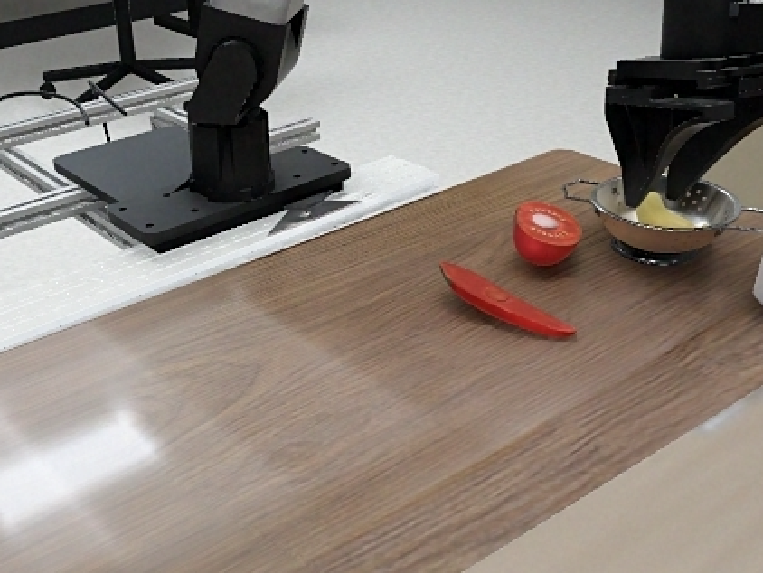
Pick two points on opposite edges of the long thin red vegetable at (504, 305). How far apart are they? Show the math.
True size ≈ 8.7 cm
Edge pixels: (441, 270), (558, 336)
Apparent size = √((558 − 441)² + (336 − 270)²) = 134 px
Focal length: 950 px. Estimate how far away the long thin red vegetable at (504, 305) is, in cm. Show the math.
Depth = focal length × true size ÷ apparent size = 950 × 8.7 ÷ 134 = 61.7 cm
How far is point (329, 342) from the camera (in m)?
0.597
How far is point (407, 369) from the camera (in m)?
0.568
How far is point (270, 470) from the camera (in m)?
0.494
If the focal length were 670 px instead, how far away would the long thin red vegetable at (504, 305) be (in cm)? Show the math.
Depth = focal length × true size ÷ apparent size = 670 × 8.7 ÷ 134 = 43.5 cm
